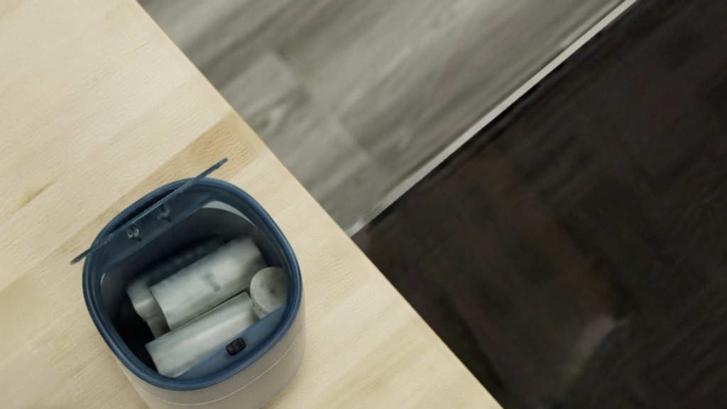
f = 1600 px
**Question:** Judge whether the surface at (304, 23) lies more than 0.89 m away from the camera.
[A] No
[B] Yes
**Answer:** B

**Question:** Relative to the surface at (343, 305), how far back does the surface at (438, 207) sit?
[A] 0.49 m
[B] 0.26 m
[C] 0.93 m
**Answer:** C

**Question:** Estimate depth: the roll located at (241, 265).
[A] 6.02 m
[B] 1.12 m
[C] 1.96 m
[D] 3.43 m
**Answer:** B

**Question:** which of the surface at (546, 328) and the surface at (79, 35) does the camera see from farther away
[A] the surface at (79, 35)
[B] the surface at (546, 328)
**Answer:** B

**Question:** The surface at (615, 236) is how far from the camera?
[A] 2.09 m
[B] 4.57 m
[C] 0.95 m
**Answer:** A

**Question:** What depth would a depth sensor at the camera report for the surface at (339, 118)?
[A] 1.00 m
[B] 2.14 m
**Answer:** B

